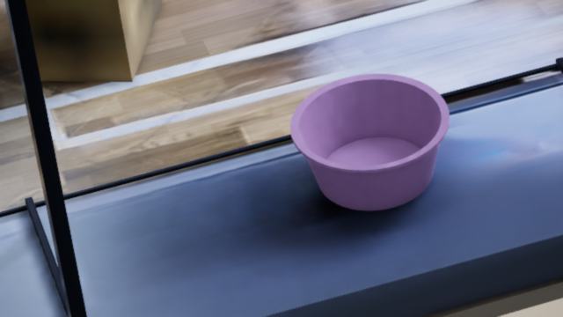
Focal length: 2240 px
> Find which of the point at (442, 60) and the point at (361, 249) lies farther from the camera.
The point at (442, 60)
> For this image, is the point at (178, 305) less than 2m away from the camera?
Nope
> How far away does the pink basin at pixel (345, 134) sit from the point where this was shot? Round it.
Approximately 4.5m
